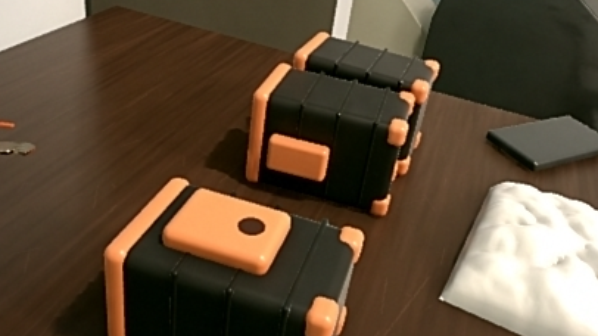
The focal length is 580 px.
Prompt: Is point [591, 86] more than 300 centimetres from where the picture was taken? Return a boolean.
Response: false

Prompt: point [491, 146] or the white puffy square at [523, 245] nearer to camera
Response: the white puffy square at [523, 245]

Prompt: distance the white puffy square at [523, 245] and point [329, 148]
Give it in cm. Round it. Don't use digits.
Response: seventeen centimetres

